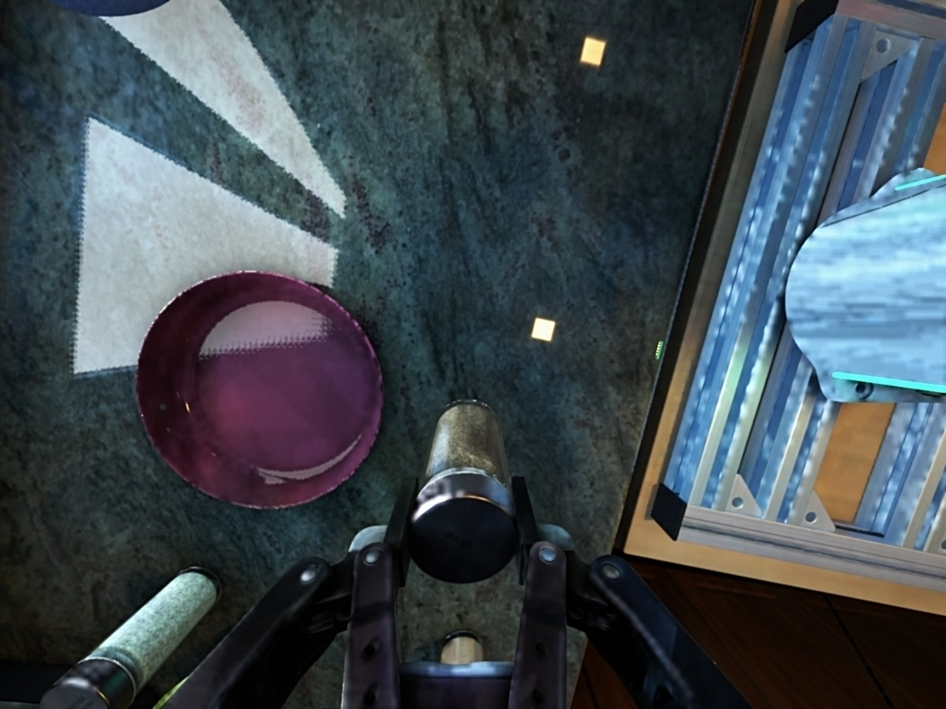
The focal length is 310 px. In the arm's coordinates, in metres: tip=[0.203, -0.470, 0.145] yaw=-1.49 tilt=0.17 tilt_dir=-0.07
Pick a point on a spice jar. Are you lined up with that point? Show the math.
Spice jar: at (471, 425)
Spot straight below the gripper: (465, 444)
Offset right in the picture ≈ 0.004 m
Offset up in the picture ≈ 0.027 m
Picture right, in the arm's axes = (cos(yaw), sin(yaw)) = (cos(-1.49), sin(-1.49)) = (0.081, -0.997)
Picture up, in the arm's axes = (-sin(yaw), cos(yaw)) = (0.997, 0.081)
Move = offset right × picture right + offset up × picture up = 0.004 × (0.081, -0.997) + 0.027 × (0.997, 0.081) = (0.027, -0.002) m
Goal = tip + move = (0.203, -0.470) + (0.027, -0.002) = (0.230, -0.472) m
Length of the move = √(0.027² + (-0.002)²) = 0.027 m
Lined up (within 0.02 m)? 0.027 ≥ 0.02, so no
